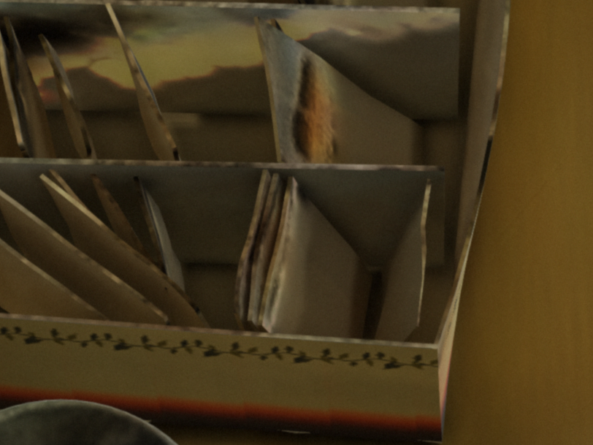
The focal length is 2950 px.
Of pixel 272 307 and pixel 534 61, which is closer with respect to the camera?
pixel 272 307

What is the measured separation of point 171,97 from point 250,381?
0.09 meters

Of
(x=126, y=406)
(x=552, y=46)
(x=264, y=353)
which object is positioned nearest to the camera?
(x=264, y=353)

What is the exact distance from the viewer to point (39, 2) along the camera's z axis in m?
0.71

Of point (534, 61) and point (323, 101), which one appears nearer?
point (323, 101)

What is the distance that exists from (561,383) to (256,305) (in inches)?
3.83

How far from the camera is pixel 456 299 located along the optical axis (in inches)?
26.88

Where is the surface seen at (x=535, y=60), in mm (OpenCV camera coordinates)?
(63, -42, 773)

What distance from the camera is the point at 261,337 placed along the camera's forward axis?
2.201ft

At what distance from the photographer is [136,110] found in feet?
2.52

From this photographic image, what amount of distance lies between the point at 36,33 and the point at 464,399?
0.14m

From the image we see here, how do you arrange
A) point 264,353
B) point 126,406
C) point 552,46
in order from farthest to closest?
point 552,46
point 126,406
point 264,353

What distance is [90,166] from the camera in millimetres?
695

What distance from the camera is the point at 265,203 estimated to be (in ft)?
2.28

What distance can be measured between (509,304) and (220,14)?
10.8 cm

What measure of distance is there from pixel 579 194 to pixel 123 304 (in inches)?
5.22

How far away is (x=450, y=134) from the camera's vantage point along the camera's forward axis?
29.97 inches

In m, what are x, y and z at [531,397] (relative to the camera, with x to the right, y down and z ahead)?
(0.059, 0.044, 0.739)

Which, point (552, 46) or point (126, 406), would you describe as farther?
point (552, 46)

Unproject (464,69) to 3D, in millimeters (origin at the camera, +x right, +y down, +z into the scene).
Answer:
(44, -40, 768)

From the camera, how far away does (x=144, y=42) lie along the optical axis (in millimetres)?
728

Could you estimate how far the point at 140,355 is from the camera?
69.0 centimetres

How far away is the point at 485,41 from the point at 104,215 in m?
0.10
